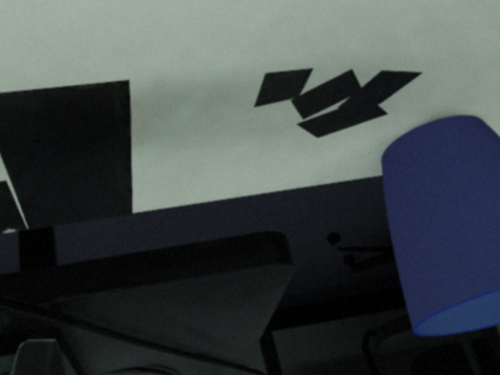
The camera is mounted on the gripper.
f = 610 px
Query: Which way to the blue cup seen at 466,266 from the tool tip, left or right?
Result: right
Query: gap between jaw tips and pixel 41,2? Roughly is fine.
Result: 4 inches
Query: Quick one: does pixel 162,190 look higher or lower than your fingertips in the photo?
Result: higher
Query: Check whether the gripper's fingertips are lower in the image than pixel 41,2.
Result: yes
